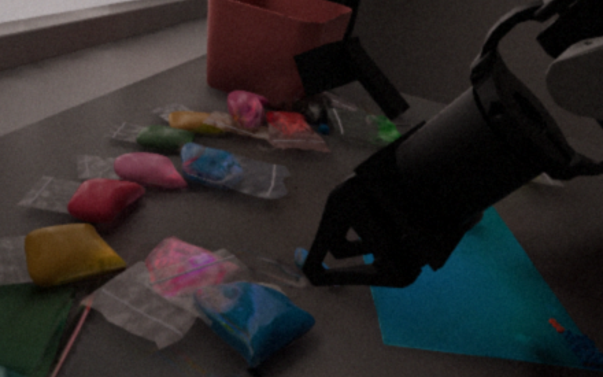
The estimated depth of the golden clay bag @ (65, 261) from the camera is 0.320 m.
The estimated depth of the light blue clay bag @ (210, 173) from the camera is 0.451 m.
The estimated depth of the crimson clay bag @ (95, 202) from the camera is 0.378 m.
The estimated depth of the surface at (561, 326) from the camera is 0.380 m.
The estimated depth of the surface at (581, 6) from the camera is 0.226 m.
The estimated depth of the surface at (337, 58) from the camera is 0.307 m.
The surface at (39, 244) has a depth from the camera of 0.330 m.
